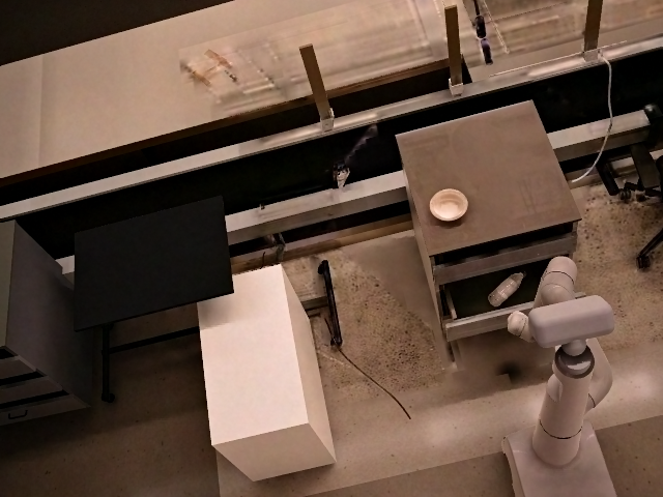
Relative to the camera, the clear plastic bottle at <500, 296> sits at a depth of 3.35 m.
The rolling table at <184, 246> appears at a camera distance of 3.39 m.
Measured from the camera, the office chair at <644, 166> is 3.28 m away.
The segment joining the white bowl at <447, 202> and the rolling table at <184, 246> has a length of 1.14 m.
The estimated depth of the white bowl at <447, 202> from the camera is 3.15 m.
